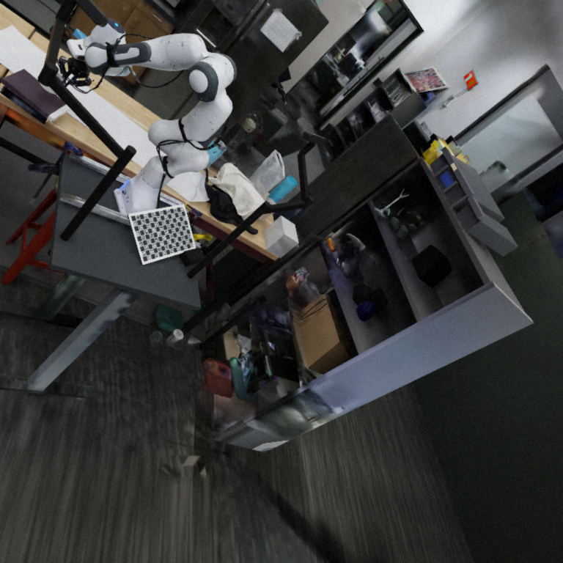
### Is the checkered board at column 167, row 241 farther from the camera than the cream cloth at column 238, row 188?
No.

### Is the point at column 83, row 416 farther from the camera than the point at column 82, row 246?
Yes.

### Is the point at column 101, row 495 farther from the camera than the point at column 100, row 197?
Yes.

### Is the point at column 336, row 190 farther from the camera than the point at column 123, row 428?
Yes.

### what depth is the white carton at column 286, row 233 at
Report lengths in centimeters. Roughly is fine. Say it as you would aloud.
Two hundred forty centimetres.

